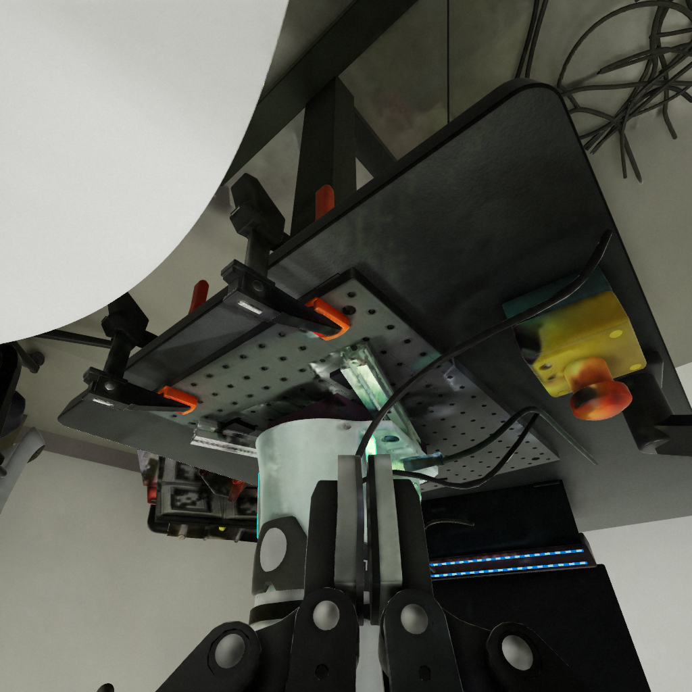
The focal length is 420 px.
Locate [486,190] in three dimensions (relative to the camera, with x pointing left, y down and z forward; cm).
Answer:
(-8.7, -9.6, 25.9)

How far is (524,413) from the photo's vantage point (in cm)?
42.8

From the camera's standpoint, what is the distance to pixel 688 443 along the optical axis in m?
0.350

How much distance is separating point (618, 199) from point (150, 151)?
125.1 centimetres

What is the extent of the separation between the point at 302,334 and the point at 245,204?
0.112 meters

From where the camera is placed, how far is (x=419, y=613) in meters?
0.083

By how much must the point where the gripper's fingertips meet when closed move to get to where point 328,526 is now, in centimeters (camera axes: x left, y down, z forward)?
(0.9, 0.8, -2.1)

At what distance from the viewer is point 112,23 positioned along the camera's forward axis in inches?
7.71

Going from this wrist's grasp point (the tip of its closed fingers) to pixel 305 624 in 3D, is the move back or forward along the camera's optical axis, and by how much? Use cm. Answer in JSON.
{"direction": "back", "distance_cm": 4.3}

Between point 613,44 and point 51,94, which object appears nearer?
point 51,94

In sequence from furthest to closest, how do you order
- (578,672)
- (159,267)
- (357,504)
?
(159,267) > (578,672) > (357,504)

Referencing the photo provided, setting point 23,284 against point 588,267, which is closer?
point 588,267

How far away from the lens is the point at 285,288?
1.070 feet

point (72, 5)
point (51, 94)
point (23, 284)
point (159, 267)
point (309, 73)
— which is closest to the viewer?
point (72, 5)

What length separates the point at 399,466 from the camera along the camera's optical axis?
1.336ft

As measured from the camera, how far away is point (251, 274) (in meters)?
0.281

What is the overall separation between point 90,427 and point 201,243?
32.72 inches

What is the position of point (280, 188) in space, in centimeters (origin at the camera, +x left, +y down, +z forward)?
(17.1, -41.1, 109.3)

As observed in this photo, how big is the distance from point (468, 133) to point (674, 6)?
868 mm

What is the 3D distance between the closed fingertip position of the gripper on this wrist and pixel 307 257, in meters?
0.206

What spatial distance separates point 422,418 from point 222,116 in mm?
362

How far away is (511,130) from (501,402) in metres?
0.309

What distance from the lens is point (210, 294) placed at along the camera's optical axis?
1412 millimetres

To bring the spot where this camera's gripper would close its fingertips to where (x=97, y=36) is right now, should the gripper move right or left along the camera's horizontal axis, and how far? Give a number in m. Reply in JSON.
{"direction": "left", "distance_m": 0.124}

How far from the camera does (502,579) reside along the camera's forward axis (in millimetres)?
673

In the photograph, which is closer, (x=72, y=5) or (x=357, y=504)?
(x=357, y=504)

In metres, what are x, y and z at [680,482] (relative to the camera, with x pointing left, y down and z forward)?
(-0.560, 0.229, 0.700)
